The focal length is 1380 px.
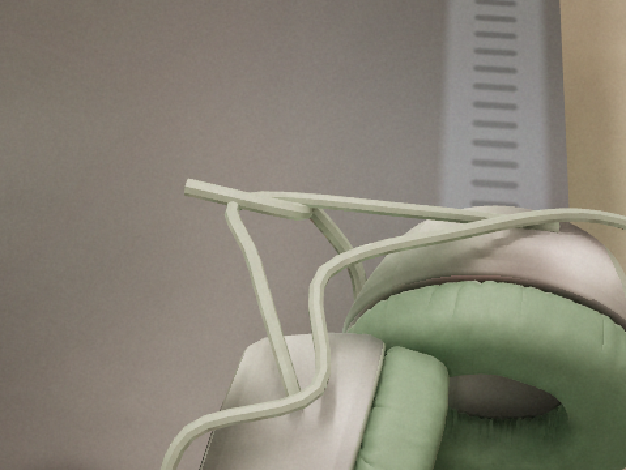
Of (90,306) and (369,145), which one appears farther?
(369,145)

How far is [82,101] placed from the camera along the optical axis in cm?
55.1

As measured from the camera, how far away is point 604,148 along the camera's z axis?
162.1cm

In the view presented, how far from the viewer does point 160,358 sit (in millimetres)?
466

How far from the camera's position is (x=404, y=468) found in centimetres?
33.2

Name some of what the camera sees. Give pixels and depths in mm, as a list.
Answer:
- green headset [366, 432]: 339 mm

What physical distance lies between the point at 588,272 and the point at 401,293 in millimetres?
52

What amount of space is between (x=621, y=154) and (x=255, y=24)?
1.10 meters

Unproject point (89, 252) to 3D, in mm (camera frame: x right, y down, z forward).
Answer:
(-80, 6, 498)

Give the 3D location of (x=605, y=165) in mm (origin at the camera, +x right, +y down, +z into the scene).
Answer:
(343, -82, 1602)

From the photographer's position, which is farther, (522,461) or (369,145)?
(369,145)

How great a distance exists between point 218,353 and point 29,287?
0.07 m

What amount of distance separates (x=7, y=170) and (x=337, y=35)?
0.489 ft

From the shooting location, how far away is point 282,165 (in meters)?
0.53

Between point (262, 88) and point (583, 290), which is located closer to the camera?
point (583, 290)

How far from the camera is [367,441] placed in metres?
0.34

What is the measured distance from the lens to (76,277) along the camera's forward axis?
49.0 centimetres

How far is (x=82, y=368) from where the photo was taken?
1.520ft
